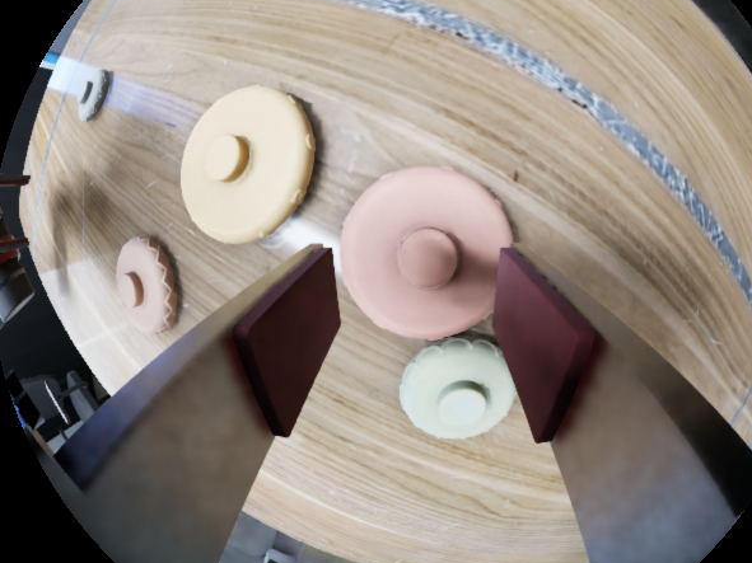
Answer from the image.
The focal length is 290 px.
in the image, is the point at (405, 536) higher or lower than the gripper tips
lower
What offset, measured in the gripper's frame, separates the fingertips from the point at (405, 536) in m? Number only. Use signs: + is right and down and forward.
[-0.005, 0.272, 0.021]
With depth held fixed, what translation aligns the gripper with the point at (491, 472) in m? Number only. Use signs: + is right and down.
[0.058, 0.168]
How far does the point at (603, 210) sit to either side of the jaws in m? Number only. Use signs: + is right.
0.109
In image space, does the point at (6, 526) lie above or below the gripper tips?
below
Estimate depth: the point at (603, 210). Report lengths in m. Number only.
0.139
